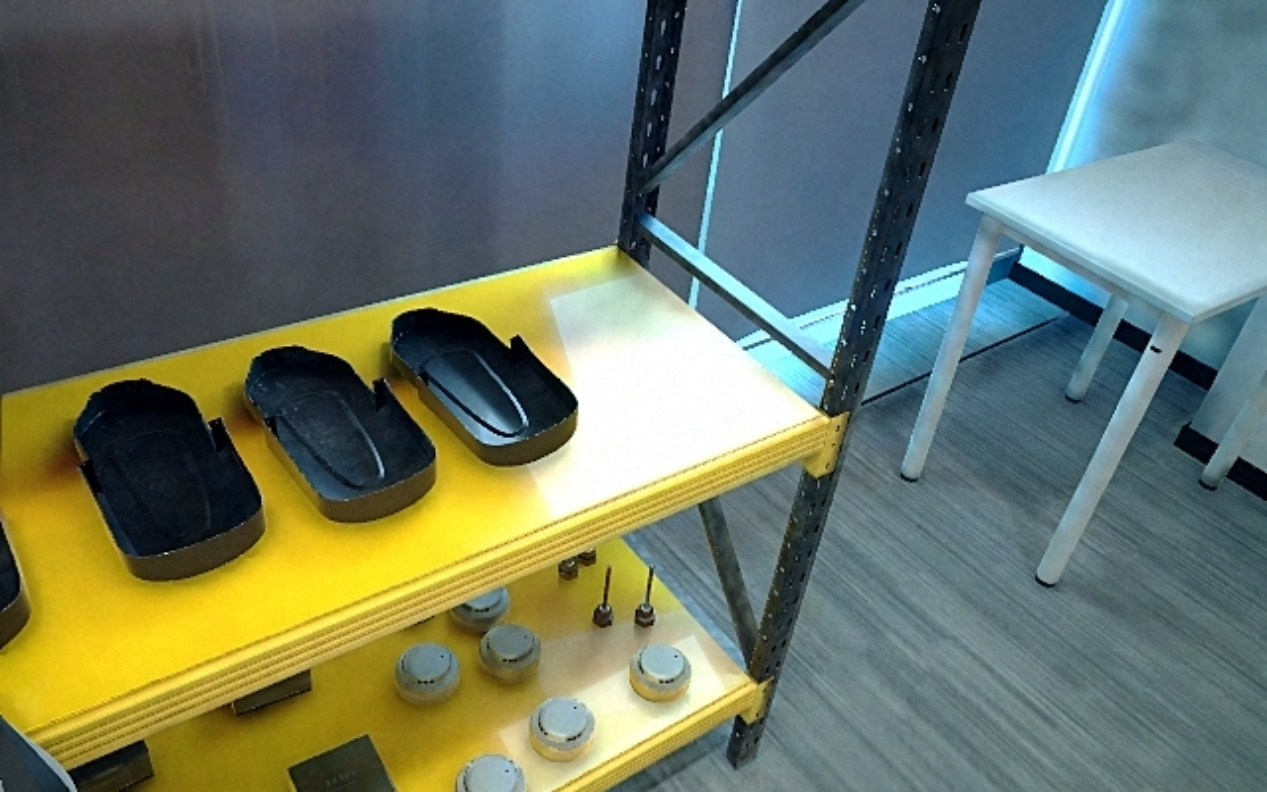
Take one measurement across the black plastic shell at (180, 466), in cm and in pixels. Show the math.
Physical span: about 16.1 cm
Edges: (95, 511), (231, 440)
Span in pixels = sqrt((231 - 95)^2 + (511 - 440)^2) = 153 px
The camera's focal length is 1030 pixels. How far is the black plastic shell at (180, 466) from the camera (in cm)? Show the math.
Depth = focal length * physical span / span in pixels = 1030 * 16.1 / 153 = 108.4 cm
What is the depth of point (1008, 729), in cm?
189.0
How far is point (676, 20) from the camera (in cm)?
143.2
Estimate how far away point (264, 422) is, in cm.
110.3
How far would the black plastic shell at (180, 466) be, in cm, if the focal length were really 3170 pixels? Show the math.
Depth = focal length * physical span / span in pixels = 3170 * 16.1 / 153 = 333.6 cm
